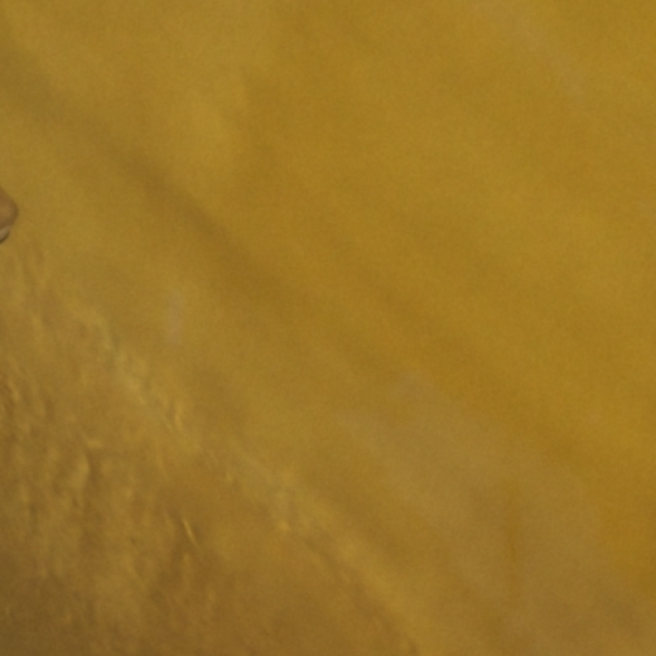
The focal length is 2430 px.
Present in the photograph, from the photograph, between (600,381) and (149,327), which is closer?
(600,381)

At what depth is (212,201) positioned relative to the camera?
41.2 centimetres

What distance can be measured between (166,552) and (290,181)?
322 millimetres

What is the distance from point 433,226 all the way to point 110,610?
0.51 m

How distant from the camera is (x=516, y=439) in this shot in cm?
39.5

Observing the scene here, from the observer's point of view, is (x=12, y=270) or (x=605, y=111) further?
(x=12, y=270)

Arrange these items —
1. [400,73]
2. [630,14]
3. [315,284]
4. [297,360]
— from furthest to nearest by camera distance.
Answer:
[297,360]
[315,284]
[400,73]
[630,14]

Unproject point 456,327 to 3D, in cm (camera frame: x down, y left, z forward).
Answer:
(0.0, -2.0, 37.4)

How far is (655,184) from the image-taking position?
288 millimetres

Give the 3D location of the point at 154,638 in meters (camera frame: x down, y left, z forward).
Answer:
(0.104, 0.058, 0.817)

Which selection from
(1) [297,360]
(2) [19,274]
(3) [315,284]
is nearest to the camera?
(3) [315,284]

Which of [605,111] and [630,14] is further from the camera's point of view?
[605,111]

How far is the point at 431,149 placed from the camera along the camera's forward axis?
32.8 cm

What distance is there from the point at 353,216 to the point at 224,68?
30 millimetres

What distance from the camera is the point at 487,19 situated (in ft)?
0.94

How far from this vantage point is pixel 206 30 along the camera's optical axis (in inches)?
13.91

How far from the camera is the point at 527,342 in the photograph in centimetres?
35.7

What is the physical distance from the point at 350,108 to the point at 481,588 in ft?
0.55

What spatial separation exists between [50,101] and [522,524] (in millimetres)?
113

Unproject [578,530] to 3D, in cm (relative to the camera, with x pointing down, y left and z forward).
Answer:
(3.4, -4.2, 40.8)

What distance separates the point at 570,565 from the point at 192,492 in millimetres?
190

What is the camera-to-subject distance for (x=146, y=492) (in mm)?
641

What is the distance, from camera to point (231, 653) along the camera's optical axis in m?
0.73
